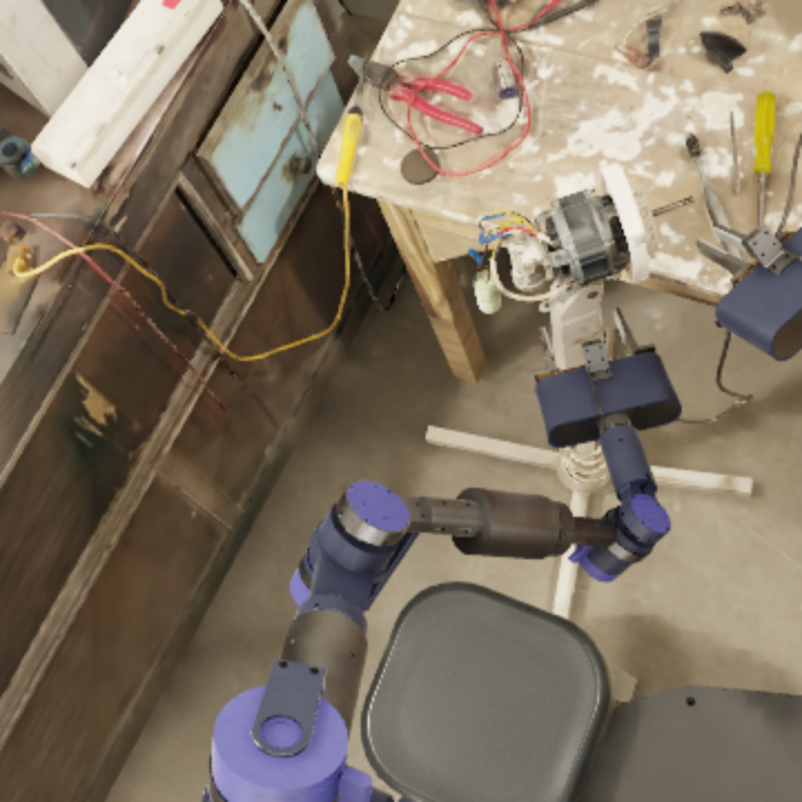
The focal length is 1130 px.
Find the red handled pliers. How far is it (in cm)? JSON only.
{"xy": [370, 72], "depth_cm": 163.2}
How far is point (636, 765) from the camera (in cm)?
161.2
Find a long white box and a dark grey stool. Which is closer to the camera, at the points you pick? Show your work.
Long white box: at (114, 112), depth ≈ 146.6 cm
Dark grey stool: at (453, 718), depth ≈ 164.2 cm
Comparison: 146.6 < 164.2
Answer: long white box
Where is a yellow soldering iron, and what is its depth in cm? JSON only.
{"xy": [346, 150], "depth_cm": 159.3}
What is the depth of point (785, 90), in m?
1.444
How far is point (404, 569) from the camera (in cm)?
223.8
